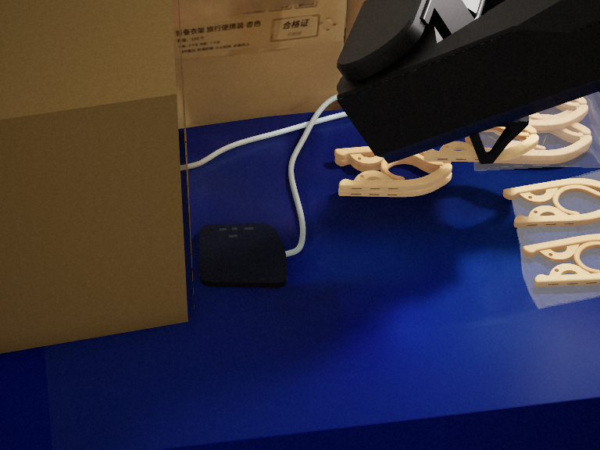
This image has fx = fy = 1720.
From the camera's point of view, is the white power cable at column 287, row 130 more than 1 meter away? Yes or no?
Answer: yes
I want to know how far the beige folding hanger at column 591, row 185 is from the camera. (in m)
Answer: 1.90 meters
What's the depth of the spot at pixel column 220, row 70 in this frame? (in m)
Answer: 1.94 meters
